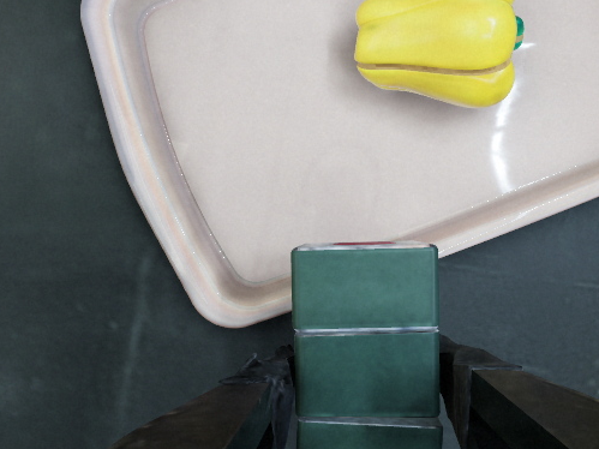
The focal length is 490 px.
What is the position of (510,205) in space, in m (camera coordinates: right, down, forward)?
(0.087, -0.008, 0.195)

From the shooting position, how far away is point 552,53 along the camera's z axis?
0.199 meters

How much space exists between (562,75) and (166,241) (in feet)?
0.580

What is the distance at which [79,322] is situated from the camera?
0.716ft

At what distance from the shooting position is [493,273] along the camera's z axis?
0.675 ft

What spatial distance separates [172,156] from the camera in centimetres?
21.0

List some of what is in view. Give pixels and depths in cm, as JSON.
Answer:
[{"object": "dark green block", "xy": [358, 376], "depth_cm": 12.2}, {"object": "yellow toy bell pepper", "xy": [413, 18], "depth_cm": 16.4}]

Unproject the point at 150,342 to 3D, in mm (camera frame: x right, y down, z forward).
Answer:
(-63, 51, 217)

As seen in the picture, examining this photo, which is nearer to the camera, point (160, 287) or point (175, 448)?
point (175, 448)

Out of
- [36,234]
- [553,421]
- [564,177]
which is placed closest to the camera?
[553,421]

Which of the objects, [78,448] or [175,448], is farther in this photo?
[78,448]

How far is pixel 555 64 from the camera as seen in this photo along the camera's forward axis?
199 mm

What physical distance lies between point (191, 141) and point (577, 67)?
0.164 m

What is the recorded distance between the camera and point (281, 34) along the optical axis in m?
0.206

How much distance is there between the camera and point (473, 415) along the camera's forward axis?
0.118 meters

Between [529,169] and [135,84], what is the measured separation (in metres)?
0.165

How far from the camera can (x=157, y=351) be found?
217 millimetres

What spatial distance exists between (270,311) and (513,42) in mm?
131
